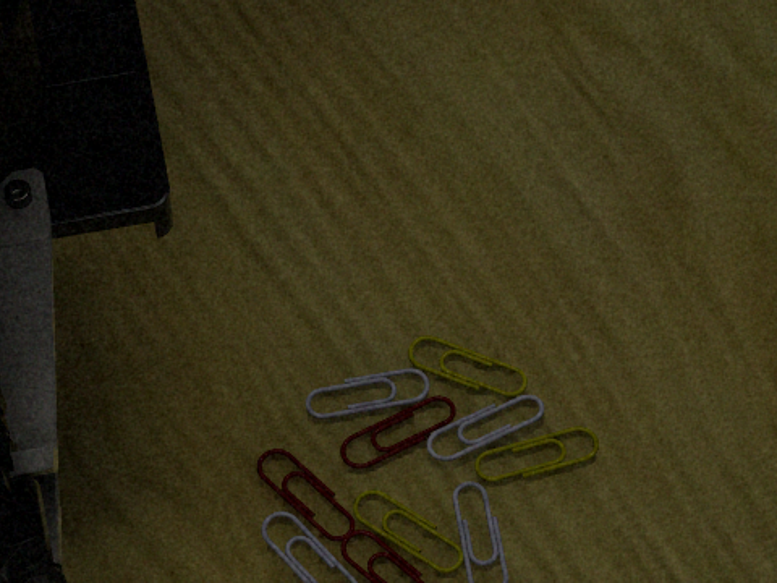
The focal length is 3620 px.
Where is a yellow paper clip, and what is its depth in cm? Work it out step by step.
Position in the image: (473, 386)
Edges: (409, 346), (525, 390)
Size in the image = sqrt((525 - 409)^2 + (390 - 346)^2) = 124 px
True size ≈ 2.9 cm
Distance = focal length * true size / size in the image = 3620 * 2.9 / 124 = 84.7 cm
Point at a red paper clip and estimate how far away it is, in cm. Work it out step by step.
Position in the image: (397, 447)
Edges: (341, 459), (454, 406)
Size in the image = sqrt((454 - 341)^2 + (459 - 406)^2) = 125 px
True size ≈ 2.9 cm
Distance = focal length * true size / size in the image = 3620 * 2.9 / 125 = 84.0 cm
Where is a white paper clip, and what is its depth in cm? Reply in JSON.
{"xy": [313, 543], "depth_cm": 80.0}
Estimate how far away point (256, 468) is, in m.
0.81
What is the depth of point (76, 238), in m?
0.84
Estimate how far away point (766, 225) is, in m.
0.84
